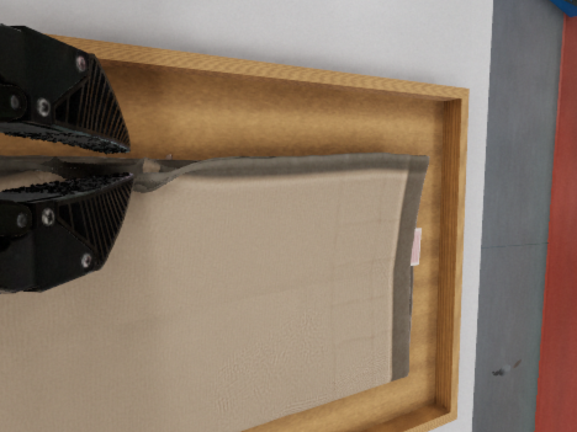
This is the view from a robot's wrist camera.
Please report the distance between the lens and the wooden tray wall at pixel x=332, y=78. Report lengths in meters. Digits only. -> 0.275
I'm checking: the spot at x=286, y=267 further than 0.14 metres from the camera? -> Yep
Is the spot at x=261, y=390 in excess of 0.2 metres from the lens? -> Yep
Which one is more distant from the lens: the spot at x=498, y=81 or the spot at x=207, y=280? -> spot at x=498, y=81
What's the camera's distance to the spot at x=339, y=315 in meters? Digits only. -> 0.307
The spot at x=449, y=161 is how far from the camera in meters? Digits only. -> 0.346
what is distance of the spot at x=104, y=352 to the camera
Report lengths in meters. Digits only. -> 0.229
